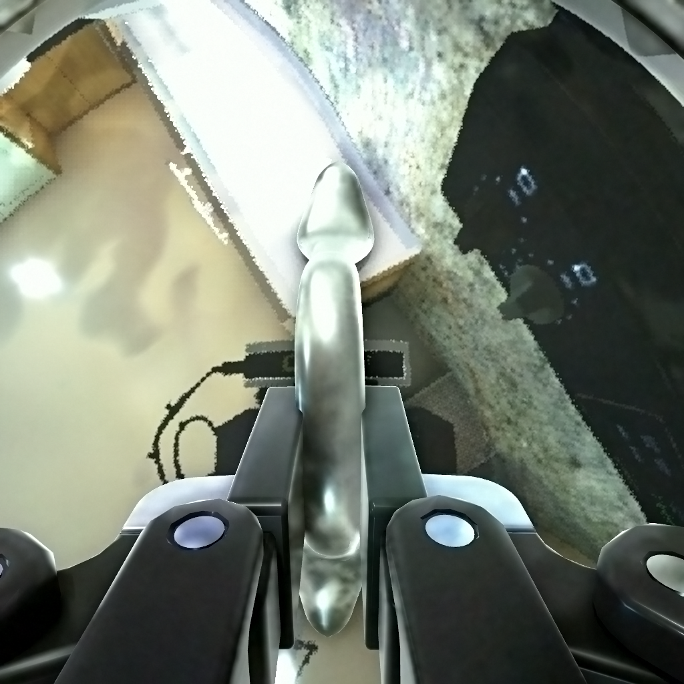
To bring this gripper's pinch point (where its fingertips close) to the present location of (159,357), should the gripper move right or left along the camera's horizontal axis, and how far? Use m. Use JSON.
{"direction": "left", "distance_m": 0.040}

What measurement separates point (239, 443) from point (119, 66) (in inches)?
3.87

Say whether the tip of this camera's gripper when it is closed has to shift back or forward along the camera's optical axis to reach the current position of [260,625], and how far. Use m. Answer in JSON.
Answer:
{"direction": "back", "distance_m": 0.046}

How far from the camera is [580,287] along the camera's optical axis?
0.12 m

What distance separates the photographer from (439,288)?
115mm

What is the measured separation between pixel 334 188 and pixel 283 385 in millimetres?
46

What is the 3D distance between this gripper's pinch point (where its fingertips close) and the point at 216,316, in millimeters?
41

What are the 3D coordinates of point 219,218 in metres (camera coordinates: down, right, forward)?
(-0.029, -0.029, 0.117)

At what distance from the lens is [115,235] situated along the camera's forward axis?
119 mm

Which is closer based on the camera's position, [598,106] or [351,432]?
[351,432]

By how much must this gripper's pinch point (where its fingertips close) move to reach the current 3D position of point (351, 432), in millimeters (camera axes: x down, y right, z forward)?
(-3, 3, -16)

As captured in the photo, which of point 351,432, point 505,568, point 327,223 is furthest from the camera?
point 327,223

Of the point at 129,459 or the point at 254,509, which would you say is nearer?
the point at 254,509

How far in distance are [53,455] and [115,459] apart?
0.61 inches

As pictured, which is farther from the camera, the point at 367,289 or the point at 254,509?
the point at 367,289

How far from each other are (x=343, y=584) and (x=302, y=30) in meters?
0.13

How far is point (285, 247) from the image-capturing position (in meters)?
0.12

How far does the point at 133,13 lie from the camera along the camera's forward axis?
0.423 ft

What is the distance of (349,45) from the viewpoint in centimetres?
12.4

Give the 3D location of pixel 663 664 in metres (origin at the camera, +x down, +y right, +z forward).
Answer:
(0.025, 0.025, 0.039)

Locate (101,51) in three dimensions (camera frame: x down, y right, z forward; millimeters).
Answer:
(-73, -61, 127)

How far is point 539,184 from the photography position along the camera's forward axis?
12.1cm

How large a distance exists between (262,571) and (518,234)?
9.7cm

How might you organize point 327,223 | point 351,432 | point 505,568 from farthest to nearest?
point 327,223 > point 351,432 > point 505,568

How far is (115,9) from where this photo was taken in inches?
5.11

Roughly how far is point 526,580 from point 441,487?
23mm

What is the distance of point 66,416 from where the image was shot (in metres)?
0.12
